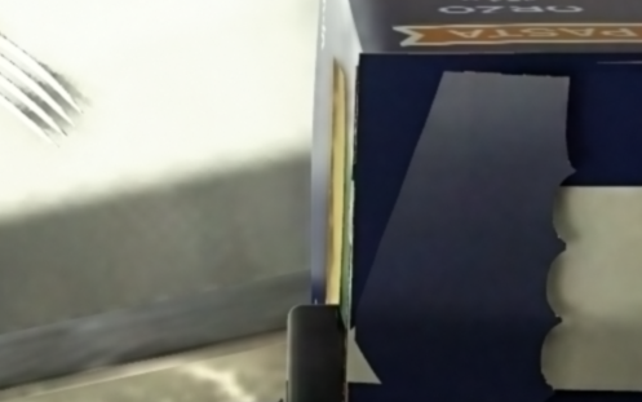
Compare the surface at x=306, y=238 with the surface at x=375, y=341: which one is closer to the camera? The surface at x=375, y=341.
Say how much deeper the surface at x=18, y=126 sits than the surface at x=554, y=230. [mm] by 326 mm
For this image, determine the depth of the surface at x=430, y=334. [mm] Somewhere near 125 mm.
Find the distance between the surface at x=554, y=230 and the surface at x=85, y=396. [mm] That's roughly 190 mm.
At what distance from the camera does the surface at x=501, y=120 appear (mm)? Its depth is about 117 mm.
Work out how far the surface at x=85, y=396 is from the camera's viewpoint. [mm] Close to 287 mm.
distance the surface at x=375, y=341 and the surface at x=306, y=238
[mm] roughly 337 mm
